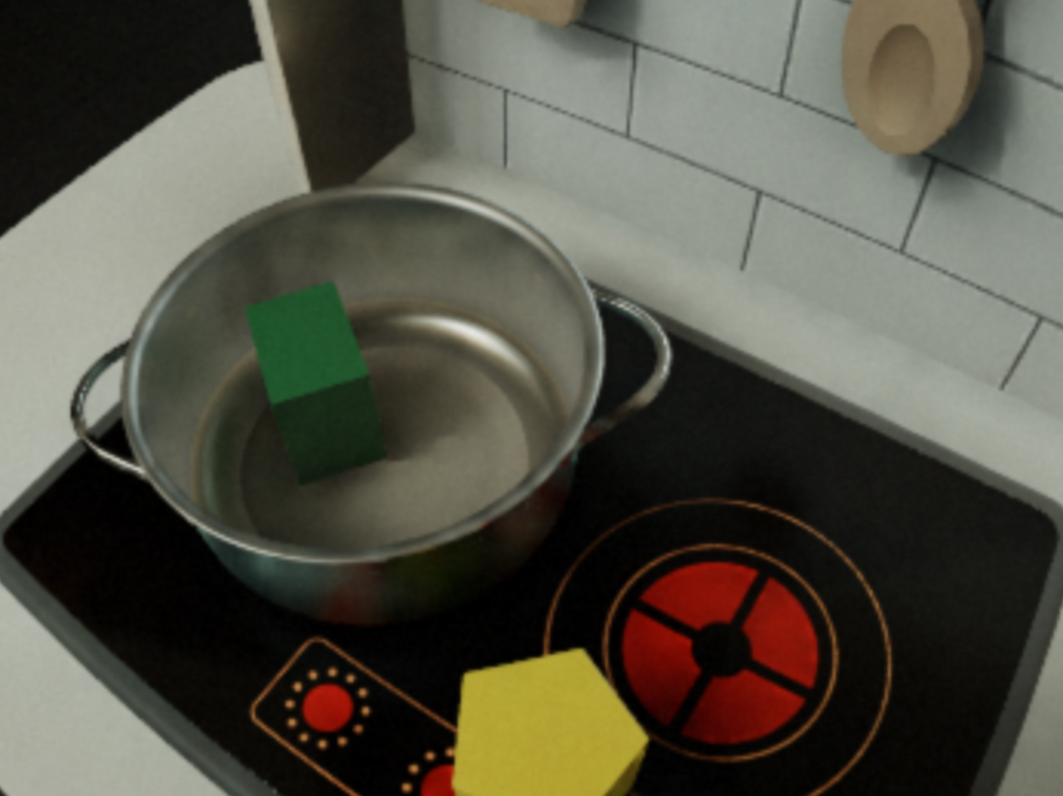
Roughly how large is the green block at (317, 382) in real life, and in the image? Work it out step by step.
Actual size: about 5.2 cm
Opposite edges: (289, 292), (345, 469)
Size in pixels = sqrt((345 - 289)^2 + (469 - 292)^2) = 186 px
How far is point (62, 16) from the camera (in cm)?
155.5
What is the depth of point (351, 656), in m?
0.228
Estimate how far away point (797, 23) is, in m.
0.251
